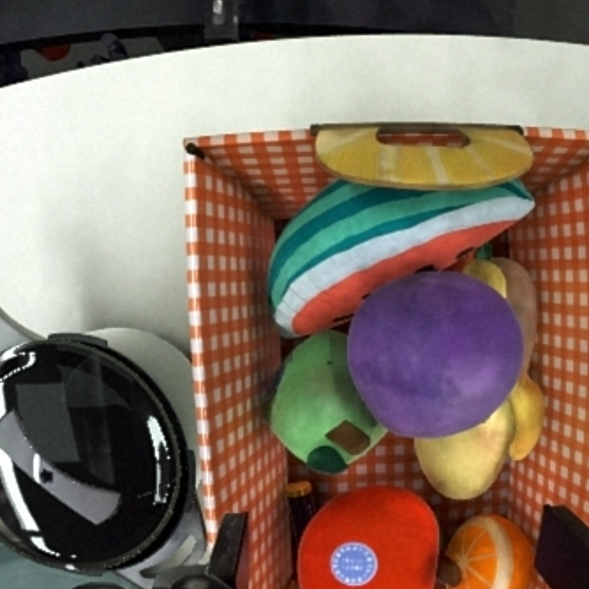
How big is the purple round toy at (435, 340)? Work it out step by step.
Real span ≈ 6.2 cm
Edges: (435, 272), (435, 438)
Apparent span = 438 - 272 = 166 px
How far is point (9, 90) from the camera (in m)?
0.30
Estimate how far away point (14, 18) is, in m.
0.33
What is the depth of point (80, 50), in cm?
101.9
